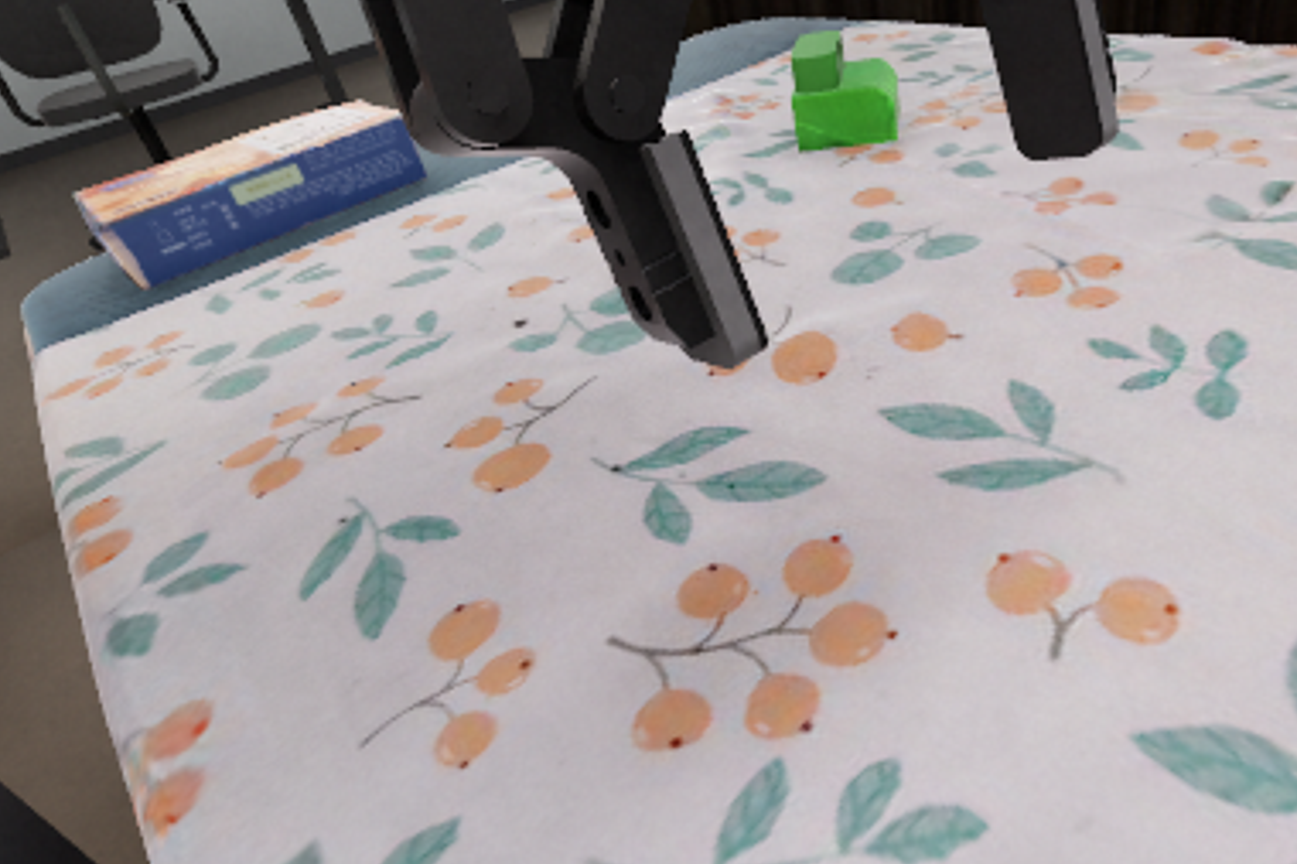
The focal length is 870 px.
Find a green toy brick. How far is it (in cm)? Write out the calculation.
Position in the image: (841, 93)
Endpoints: (837, 31), (850, 146)
Span in pixels = √((850 − 837)² + (146 − 31)²) = 116 px
Real span ≈ 7.4 cm
Distance from the camera = focal length × real span / span in pixels = 870 × 7.4 / 116 = 55.5 cm
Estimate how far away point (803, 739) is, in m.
0.219
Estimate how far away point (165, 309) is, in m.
0.529
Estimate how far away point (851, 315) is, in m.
0.376
